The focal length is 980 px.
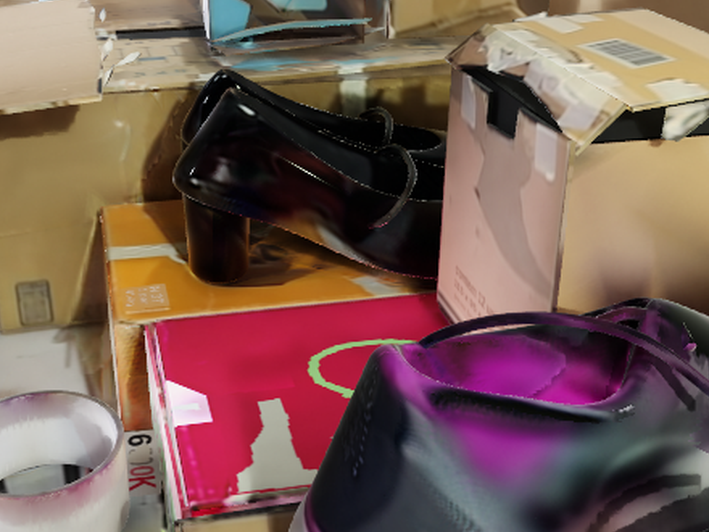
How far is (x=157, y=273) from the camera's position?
56.2 cm

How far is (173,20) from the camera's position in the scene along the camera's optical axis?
78.5cm

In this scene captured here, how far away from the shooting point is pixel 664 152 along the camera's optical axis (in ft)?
1.236

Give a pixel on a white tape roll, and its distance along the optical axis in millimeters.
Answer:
(10,440), 476 millimeters

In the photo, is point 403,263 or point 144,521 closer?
point 144,521

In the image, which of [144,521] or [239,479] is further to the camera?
[144,521]

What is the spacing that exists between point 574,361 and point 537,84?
0.412 ft

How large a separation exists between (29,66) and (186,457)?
0.280 m

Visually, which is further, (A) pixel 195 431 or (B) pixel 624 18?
(B) pixel 624 18

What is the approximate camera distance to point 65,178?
0.636 meters

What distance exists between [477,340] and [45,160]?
390 millimetres

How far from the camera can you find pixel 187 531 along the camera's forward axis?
13.85 inches

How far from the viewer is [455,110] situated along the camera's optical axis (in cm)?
47.0

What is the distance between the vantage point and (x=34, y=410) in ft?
1.559

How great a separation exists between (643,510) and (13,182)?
470 millimetres

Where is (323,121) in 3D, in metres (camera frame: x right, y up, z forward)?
(-0.021, 0.095, 0.641)

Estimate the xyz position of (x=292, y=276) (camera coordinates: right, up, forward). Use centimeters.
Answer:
(-3.6, -0.6, 56.5)

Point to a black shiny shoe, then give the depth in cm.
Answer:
[376, 220], 53.2 cm

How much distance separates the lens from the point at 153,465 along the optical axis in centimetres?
49.6
